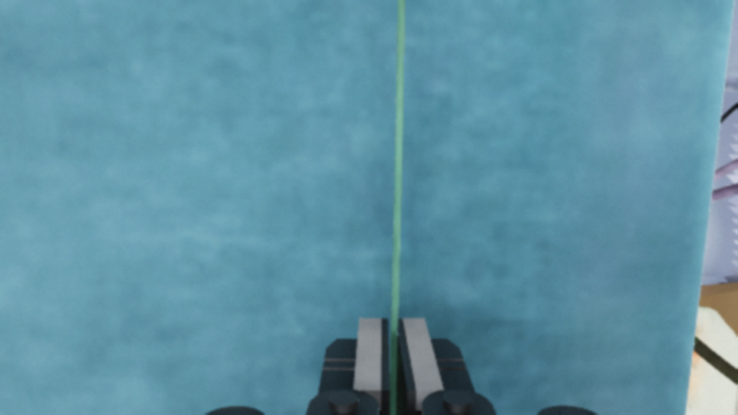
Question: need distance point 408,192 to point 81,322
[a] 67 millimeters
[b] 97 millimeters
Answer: [b] 97 millimeters

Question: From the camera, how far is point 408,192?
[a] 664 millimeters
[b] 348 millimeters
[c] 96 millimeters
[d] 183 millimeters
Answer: [d] 183 millimeters

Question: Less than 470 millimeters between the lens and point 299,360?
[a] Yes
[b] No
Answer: [a] Yes

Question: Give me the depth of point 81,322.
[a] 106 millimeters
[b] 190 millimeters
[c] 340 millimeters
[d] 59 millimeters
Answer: [b] 190 millimeters

